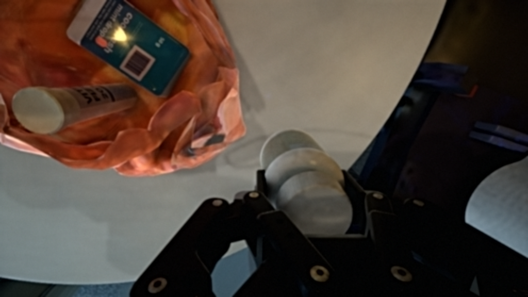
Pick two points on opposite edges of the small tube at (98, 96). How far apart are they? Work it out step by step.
Actual size ~ 3.0 cm
Edges: (97, 85), (100, 116)
Size in pixels = sqrt((100 - 97)**2 + (116 - 85)**2) = 31 px
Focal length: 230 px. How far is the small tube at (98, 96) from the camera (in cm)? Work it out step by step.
Depth = focal length * actual size / size in pixels = 230 * 3.0 / 31 = 22.3 cm
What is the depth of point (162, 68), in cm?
23.0
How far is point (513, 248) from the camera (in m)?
0.311
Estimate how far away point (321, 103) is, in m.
0.283
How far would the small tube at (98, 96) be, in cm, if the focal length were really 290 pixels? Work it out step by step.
Depth = focal length * actual size / size in pixels = 290 * 3.0 / 31 = 28.1 cm
